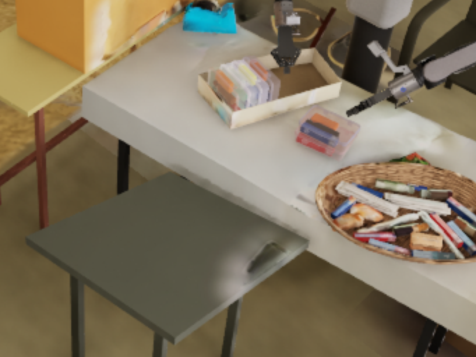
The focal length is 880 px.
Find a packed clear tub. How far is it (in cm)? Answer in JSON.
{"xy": [345, 133], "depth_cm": 256.6}
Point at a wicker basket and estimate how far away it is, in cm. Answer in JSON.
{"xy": [440, 176], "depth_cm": 249.6}
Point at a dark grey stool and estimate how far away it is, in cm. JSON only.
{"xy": [172, 269], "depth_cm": 230.8}
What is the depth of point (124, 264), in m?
2.31
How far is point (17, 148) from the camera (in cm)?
351.3
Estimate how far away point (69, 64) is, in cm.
281.3
